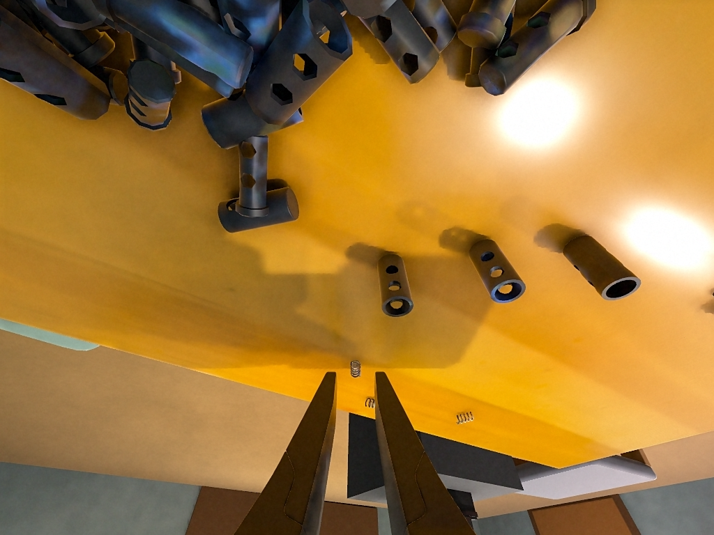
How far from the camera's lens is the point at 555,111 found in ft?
0.199

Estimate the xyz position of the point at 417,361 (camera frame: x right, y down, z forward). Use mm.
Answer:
(28, 43, 127)

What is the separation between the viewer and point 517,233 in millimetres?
81

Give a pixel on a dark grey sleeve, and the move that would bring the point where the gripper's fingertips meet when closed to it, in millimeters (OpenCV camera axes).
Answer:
(289, 208), offset (-16, -62, -51)

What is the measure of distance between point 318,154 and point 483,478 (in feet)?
1.156

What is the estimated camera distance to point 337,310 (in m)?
0.104

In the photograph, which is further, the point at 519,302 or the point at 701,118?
the point at 519,302

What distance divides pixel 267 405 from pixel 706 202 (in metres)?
1.500

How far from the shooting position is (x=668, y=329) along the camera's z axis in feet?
0.364

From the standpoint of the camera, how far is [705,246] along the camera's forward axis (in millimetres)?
84

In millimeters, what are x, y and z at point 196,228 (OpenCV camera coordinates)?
(-47, -11, 80)

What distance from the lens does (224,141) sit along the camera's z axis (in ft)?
0.183

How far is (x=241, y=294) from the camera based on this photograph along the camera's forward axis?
0.322ft

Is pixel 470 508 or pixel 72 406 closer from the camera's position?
pixel 470 508

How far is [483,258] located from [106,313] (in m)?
0.137

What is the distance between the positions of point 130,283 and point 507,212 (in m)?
0.122

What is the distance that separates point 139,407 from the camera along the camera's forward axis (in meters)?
1.319

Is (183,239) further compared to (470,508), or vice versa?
(470,508)
